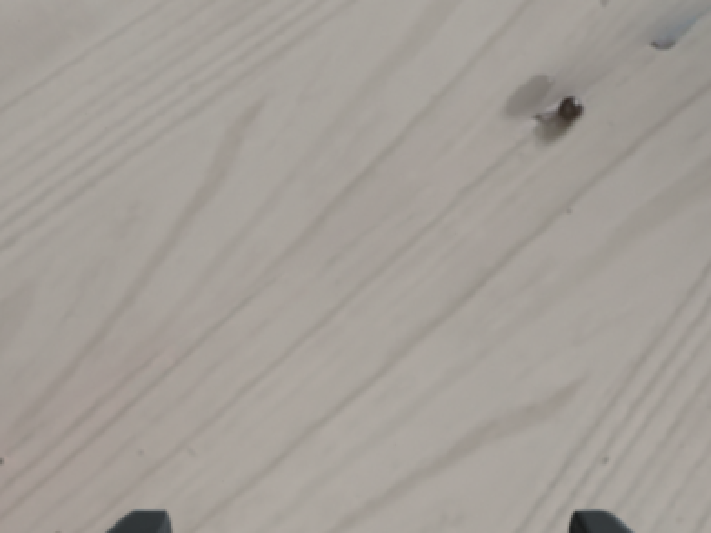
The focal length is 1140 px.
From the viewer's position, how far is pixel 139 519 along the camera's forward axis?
83 mm

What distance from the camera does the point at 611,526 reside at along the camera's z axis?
0.264 ft

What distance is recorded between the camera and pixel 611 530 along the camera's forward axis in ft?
0.26

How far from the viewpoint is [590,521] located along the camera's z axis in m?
0.08

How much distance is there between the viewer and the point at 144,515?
8.3 cm
